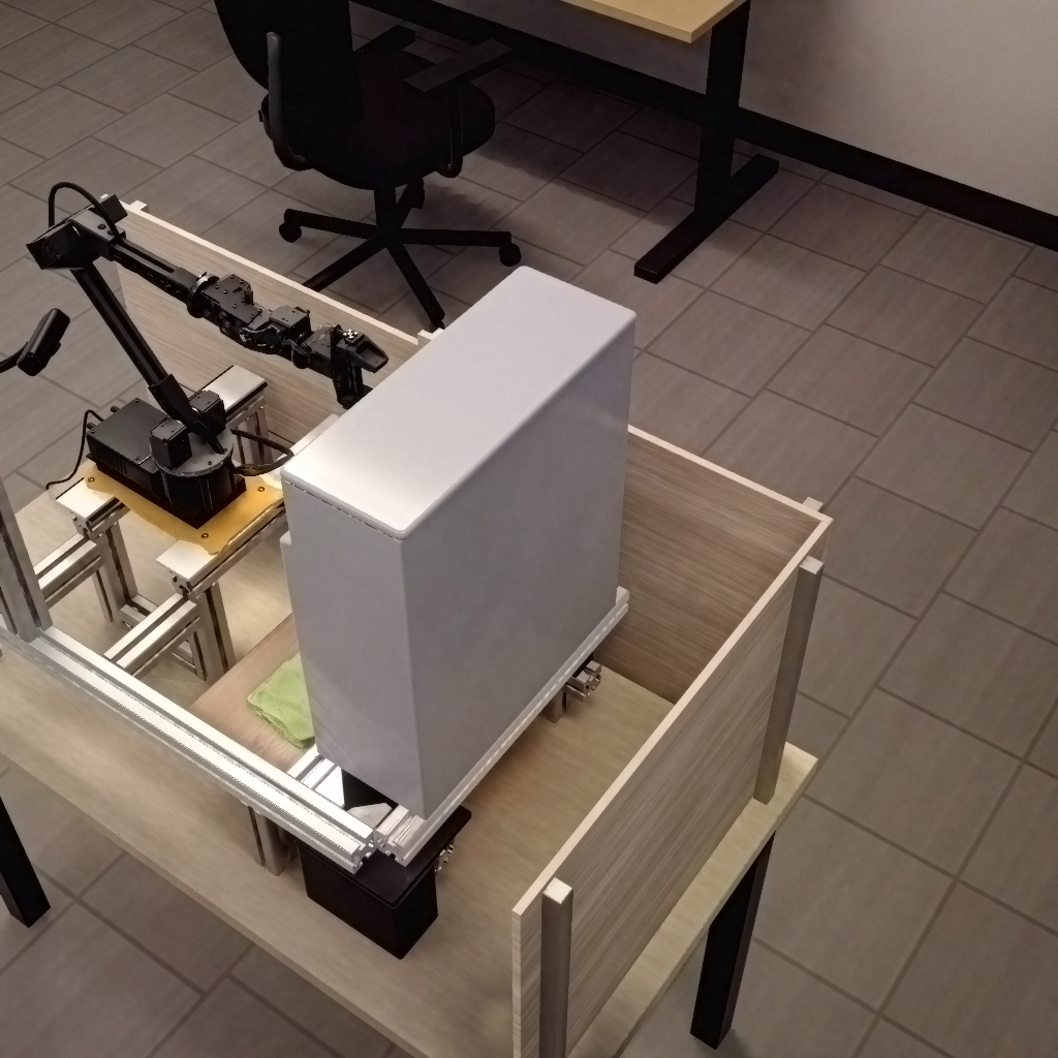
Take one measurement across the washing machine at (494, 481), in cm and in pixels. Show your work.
Physical span ≈ 51.2 cm
Endpoints: (307, 696), (635, 322)
Apparent span = sqrt((635 - 307)^2 + (696 - 322)^2) = 497 px
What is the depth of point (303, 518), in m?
1.33
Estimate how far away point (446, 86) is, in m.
3.09
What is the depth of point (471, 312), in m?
1.46
